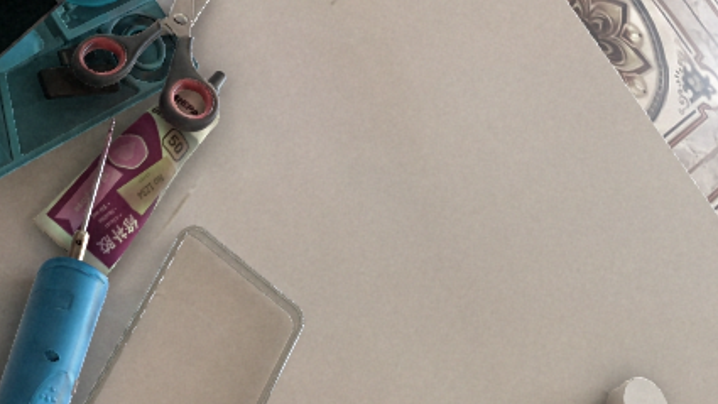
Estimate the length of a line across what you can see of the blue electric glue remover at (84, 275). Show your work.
True size ≈ 3.1 cm
Opposite edges: (45, 262), (107, 283)
Size in the image = √((107 − 45)² + (283 − 262)²) = 65 px
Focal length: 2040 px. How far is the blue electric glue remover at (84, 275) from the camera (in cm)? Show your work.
Depth = focal length × true size / size in the image = 2040 × 3.1 / 65 = 97.3 cm
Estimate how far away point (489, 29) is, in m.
1.24
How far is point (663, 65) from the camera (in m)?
2.46
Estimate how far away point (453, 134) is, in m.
1.18
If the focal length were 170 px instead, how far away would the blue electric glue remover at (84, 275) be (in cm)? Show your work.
Depth = focal length × true size / size in the image = 170 × 3.1 / 65 = 8.1 cm
